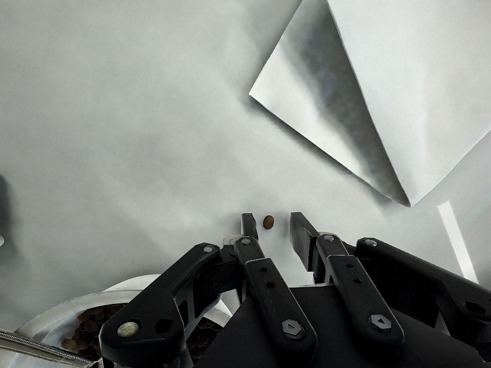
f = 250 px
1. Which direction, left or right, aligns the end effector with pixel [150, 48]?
left
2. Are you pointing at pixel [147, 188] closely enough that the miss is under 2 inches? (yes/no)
No.
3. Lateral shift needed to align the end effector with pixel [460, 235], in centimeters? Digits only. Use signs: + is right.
15.1
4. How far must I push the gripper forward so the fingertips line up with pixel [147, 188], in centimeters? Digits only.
0.7
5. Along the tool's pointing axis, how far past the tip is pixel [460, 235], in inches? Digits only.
0.3
